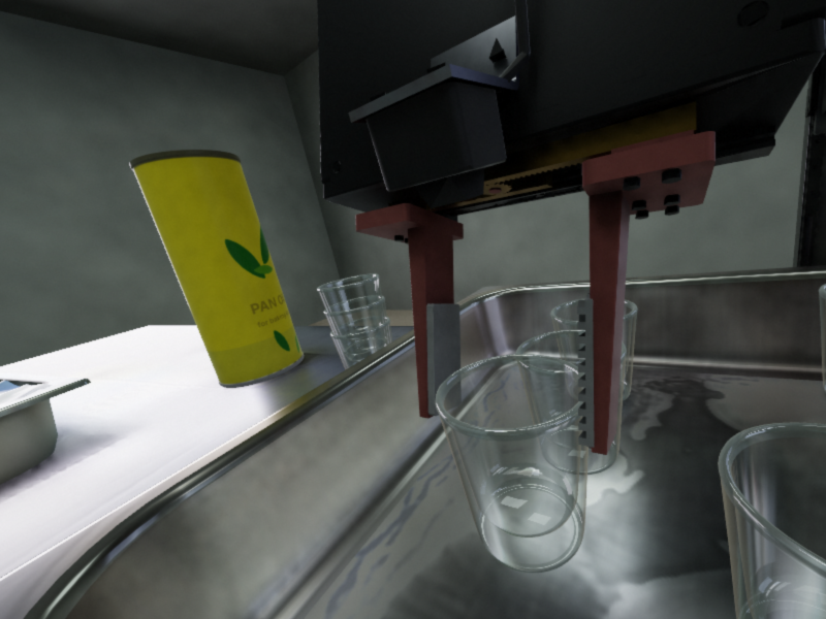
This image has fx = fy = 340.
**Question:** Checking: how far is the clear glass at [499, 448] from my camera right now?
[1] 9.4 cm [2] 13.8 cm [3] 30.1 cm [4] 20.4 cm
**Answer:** 1

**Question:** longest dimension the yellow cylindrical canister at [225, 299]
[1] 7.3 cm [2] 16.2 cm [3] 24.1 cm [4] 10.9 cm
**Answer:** 3

